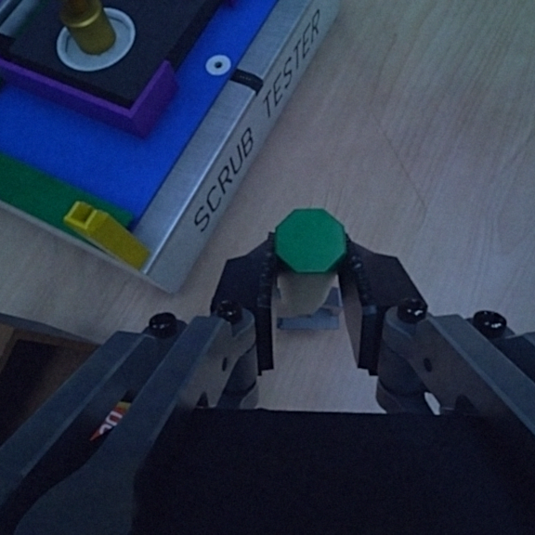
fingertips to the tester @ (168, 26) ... 170 millimeters
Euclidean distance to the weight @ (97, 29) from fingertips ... 178 millimeters
